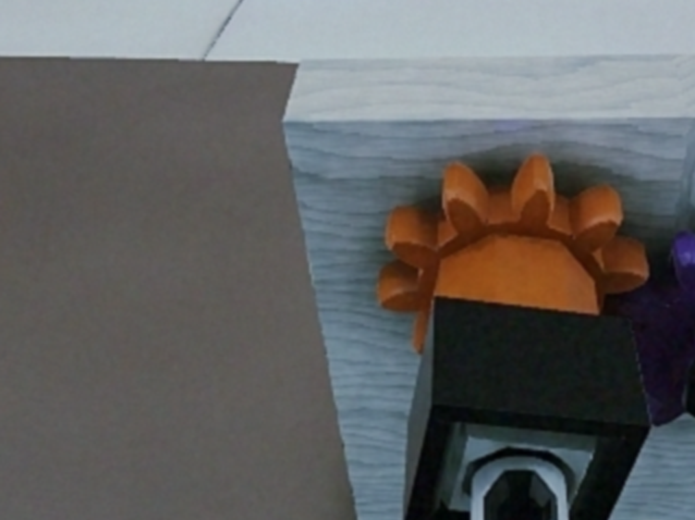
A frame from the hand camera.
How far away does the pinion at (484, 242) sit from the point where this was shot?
180mm
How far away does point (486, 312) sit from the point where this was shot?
161mm
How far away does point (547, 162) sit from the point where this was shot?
177mm
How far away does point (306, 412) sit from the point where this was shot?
381mm
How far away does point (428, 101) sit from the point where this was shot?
184mm
